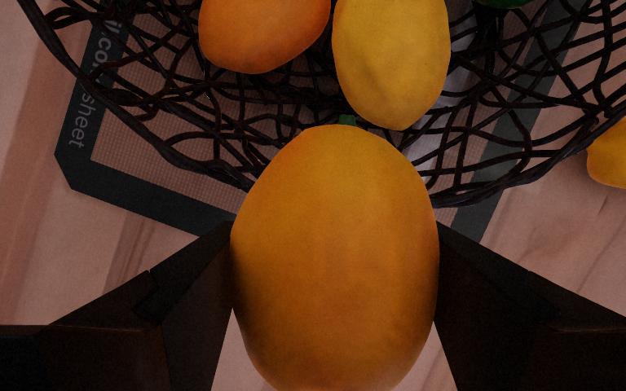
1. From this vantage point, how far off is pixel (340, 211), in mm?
It's about 75 mm away.
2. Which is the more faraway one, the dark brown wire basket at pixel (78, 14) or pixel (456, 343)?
the dark brown wire basket at pixel (78, 14)
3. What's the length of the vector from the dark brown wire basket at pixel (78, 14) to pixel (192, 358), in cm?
About 17.3 cm apart.
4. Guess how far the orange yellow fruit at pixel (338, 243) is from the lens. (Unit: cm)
Approximately 7.5 cm.
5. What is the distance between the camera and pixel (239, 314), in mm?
I'd estimate 90 mm.
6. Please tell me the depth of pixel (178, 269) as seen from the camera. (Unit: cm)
7.5 cm or so.
